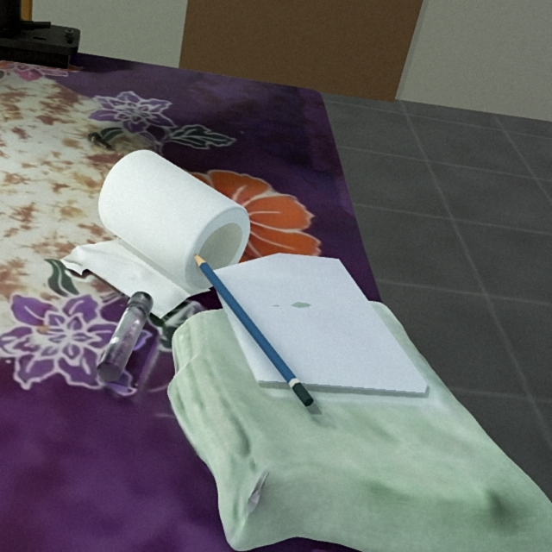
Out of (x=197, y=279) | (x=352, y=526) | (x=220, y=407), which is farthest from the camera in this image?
(x=197, y=279)

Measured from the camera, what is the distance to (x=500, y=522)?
47.9 centimetres

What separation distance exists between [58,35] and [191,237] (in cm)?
50.4

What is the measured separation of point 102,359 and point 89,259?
13.2 centimetres

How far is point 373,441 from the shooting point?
0.511 meters

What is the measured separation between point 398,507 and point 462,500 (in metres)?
0.038

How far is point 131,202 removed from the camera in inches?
25.96

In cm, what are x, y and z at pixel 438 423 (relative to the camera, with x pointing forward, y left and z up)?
(53.5, -10.4, -9.5)

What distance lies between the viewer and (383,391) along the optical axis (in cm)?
55.3

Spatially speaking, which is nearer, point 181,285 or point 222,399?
point 222,399

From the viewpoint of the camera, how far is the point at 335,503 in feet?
1.566

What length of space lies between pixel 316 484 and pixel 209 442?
7.4 cm

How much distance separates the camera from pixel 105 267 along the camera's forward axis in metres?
0.664

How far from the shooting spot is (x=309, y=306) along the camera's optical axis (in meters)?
0.613

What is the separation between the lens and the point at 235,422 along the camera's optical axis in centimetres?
50.3

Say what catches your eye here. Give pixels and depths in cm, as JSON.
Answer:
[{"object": "white paper towel roll", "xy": [148, 221], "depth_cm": 65.0}, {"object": "blue pencil", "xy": [244, 319], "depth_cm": 57.3}]

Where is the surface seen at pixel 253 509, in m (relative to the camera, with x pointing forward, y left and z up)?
(0.459, 0.013, -0.129)

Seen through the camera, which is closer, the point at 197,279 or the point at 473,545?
the point at 473,545
